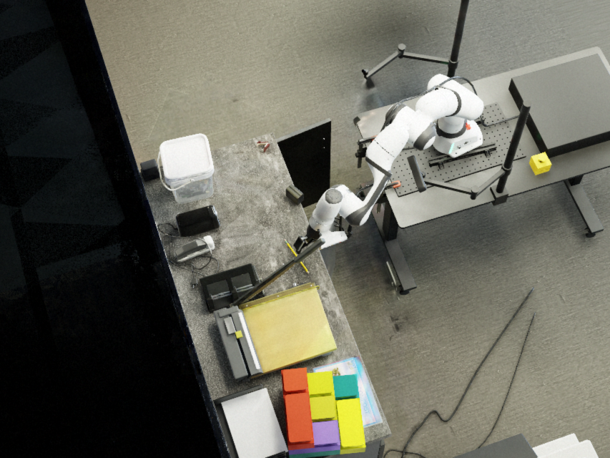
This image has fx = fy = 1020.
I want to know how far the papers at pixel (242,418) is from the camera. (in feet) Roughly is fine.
13 feet

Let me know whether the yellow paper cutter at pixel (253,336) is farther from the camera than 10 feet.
Yes

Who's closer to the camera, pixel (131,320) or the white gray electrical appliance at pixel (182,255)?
The white gray electrical appliance at pixel (182,255)

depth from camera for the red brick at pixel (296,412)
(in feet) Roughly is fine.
12 feet

